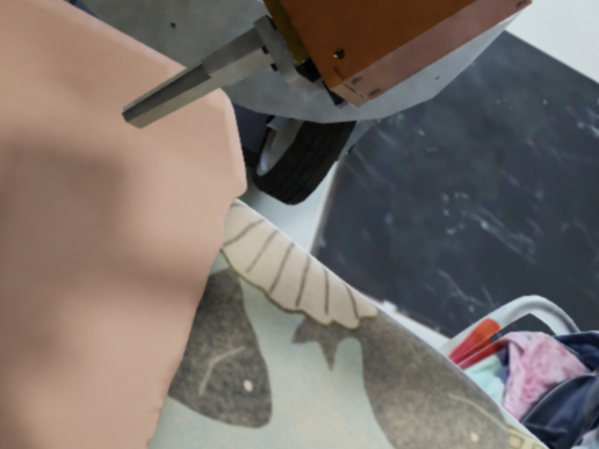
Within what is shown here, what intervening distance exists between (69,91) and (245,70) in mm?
214

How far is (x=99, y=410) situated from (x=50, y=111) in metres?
0.158

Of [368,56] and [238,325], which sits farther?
[238,325]

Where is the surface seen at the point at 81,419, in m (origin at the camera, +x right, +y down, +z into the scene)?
(-0.099, 0.089, 0.894)

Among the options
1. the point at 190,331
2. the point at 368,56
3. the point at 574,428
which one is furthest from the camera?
the point at 574,428

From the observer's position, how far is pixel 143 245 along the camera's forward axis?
0.952 metres

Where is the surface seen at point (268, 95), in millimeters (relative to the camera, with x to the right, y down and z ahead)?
(-28, -115, 1745)

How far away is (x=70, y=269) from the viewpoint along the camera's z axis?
92.7 centimetres

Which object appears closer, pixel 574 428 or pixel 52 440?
pixel 52 440

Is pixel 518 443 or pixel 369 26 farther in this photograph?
pixel 518 443

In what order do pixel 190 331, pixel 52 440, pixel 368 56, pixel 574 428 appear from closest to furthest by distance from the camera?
pixel 368 56 → pixel 52 440 → pixel 190 331 → pixel 574 428

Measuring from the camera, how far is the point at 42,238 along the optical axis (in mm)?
928

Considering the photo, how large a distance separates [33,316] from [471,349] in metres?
0.795

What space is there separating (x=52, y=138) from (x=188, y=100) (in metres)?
0.185

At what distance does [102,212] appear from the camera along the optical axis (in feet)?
3.117

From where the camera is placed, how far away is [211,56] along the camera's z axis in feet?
2.525

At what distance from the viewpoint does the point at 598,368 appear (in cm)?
163.4

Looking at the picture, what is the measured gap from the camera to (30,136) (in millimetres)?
952

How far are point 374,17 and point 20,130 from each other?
0.876 feet

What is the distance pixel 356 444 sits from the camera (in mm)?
959

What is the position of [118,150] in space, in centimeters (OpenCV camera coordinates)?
(-9.0, -3.7, 97.2)

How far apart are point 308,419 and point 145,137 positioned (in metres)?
0.164

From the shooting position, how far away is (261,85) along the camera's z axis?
1734 millimetres
